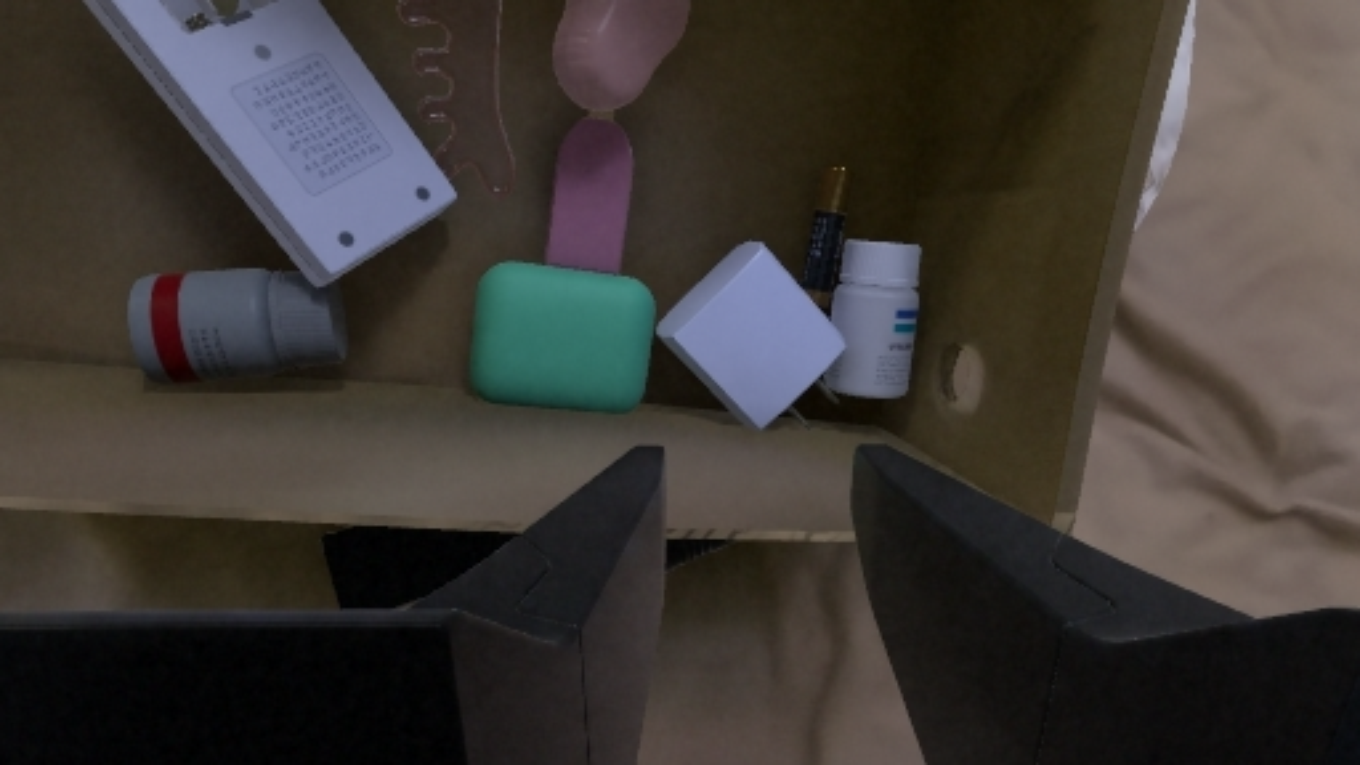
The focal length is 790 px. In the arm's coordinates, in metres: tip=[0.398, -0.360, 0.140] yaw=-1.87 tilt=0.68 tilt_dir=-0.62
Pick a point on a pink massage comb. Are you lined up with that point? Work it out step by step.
Pink massage comb: pixel (492, 168)
Where the gripper would land if lowered straight down: (663, 521)
Error right in the picture ≈ -0.041 m
Error up in the picture ≈ 0.105 m
Picture right, in the arm's axes = (cos(yaw), sin(yaw)) = (cos(-1.87), sin(-1.87)) = (-0.295, -0.956)
Picture up, in the arm's axes = (-sin(yaw), cos(yaw)) = (0.956, -0.295)
Move = error right × picture right + error up × picture up = -0.041 × (-0.295, -0.956) + 0.105 × (0.956, -0.295) = (0.112, 0.008) m
New position = tip + move = (0.398, -0.360) + (0.112, 0.008) = (0.510, -0.352) m
Length of the move = √(0.112² + 0.008²) = 0.112 m
Lined up (within 0.02 m)? 0.112 ≥ 0.02, so no
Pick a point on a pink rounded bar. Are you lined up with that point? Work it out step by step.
Pink rounded bar: pixel (593, 248)
Where the gripper would land if lowered straight down: (663, 521)
Error right in the picture ≈ -0.010 m
Error up in the picture ≈ 0.086 m
Picture right, in the arm's axes = (cos(yaw), sin(yaw)) = (cos(-1.87), sin(-1.87)) = (-0.295, -0.956)
Picture up, in the arm's axes = (-sin(yaw), cos(yaw)) = (0.956, -0.295)
Move = error right × picture right + error up × picture up = -0.010 × (-0.295, -0.956) + 0.086 × (0.956, -0.295) = (0.085, -0.016) m
New position = tip + move = (0.398, -0.360) + (0.085, -0.016) = (0.483, -0.376) m
Length of the move = √(0.085² + (-0.016)²) = 0.086 m
Lined up (within 0.02 m)? 0.086 ≥ 0.02, so no
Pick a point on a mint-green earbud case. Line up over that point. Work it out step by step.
Mint-green earbud case: pixel (535, 322)
Where the gripper would land if lowered straight down: (663, 521)
Error right in the picture ≈ -0.026 m
Error up in the picture ≈ 0.062 m
Picture right, in the arm's axes = (cos(yaw), sin(yaw)) = (cos(-1.87), sin(-1.87)) = (-0.295, -0.956)
Picture up, in the arm's axes = (-sin(yaw), cos(yaw)) = (0.956, -0.295)
Move = error right × picture right + error up × picture up = -0.026 × (-0.295, -0.956) + 0.062 × (0.956, -0.295) = (0.067, 0.007) m
New position = tip + move = (0.398, -0.360) + (0.067, 0.007) = (0.465, -0.353) m
Length of the move = √(0.067² + 0.007²) = 0.067 m
Lined up already (within 0.02 m)? 0.067 ≥ 0.02, so no
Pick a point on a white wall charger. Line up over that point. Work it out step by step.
White wall charger: pixel (779, 336)
Where the gripper would land if lowered straight down: (663, 521)
Error right in the picture ≈ 0.045 m
Error up in the picture ≈ 0.060 m
Picture right, in the arm's axes = (cos(yaw), sin(yaw)) = (cos(-1.87), sin(-1.87)) = (-0.295, -0.956)
Picture up, in the arm's axes = (-sin(yaw), cos(yaw)) = (0.956, -0.295)
Move = error right × picture right + error up × picture up = 0.045 × (-0.295, -0.956) + 0.060 × (0.956, -0.295) = (0.044, -0.061) m
New position = tip + move = (0.398, -0.360) + (0.044, -0.061) = (0.442, -0.421) m
Length of the move = √(0.044² + (-0.061)²) = 0.075 m
Lined up already (within 0.02 m)? 0.075 ≥ 0.02, so no
